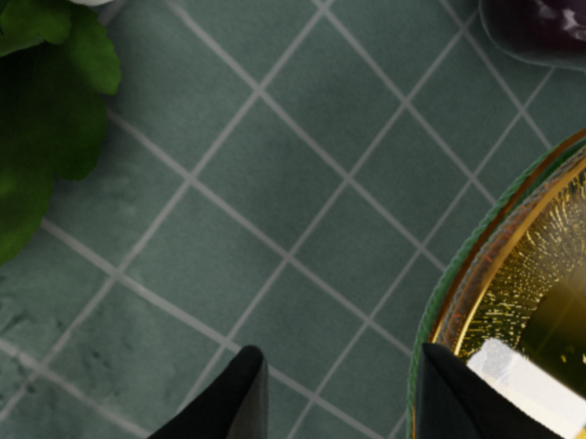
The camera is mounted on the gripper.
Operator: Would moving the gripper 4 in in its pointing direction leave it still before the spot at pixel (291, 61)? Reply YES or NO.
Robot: NO
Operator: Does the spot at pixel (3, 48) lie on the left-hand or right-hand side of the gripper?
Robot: Left
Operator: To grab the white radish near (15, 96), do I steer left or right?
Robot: Left
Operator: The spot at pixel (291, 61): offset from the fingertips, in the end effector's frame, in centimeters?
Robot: Left 1.8 cm; up 7.8 cm; forward 7.9 cm
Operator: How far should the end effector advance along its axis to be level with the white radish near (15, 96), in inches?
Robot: Roughly 1.1 in
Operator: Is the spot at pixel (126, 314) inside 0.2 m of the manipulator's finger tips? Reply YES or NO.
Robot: YES
